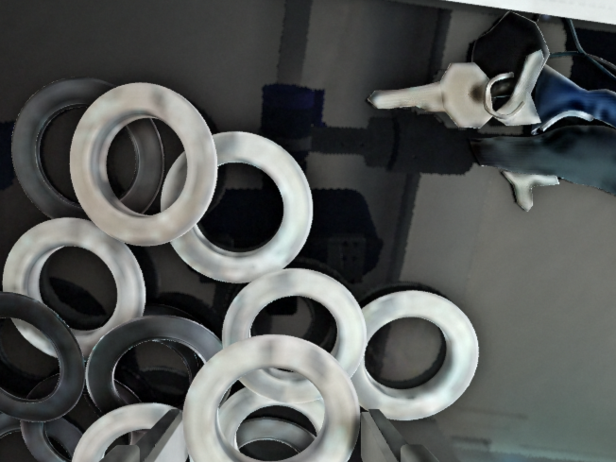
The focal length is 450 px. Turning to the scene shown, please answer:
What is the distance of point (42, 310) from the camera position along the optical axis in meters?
0.190

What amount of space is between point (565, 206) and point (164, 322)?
0.187 meters

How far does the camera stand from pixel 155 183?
0.195 meters

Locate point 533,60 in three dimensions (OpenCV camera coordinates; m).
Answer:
(0.090, -0.068, 0.188)

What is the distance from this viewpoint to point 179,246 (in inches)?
7.60

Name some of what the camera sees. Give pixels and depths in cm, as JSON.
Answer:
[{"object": "keys", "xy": [523, 47], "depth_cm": 18.8}, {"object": "white ring", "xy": [338, 438], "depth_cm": 16.2}]

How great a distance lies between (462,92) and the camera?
0.188 m

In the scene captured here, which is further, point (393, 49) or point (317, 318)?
point (317, 318)

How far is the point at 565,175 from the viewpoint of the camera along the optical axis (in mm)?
203

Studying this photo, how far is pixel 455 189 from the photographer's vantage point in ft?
0.670

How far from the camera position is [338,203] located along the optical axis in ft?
0.665

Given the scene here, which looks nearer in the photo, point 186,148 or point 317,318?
point 186,148

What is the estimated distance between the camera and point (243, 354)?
15.6cm

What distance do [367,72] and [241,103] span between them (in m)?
0.055

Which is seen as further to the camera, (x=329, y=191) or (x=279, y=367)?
(x=329, y=191)

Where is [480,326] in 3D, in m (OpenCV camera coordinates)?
(0.082, 0.046, 0.217)

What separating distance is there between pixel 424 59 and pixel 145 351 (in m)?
0.184

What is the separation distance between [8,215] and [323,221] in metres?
0.143
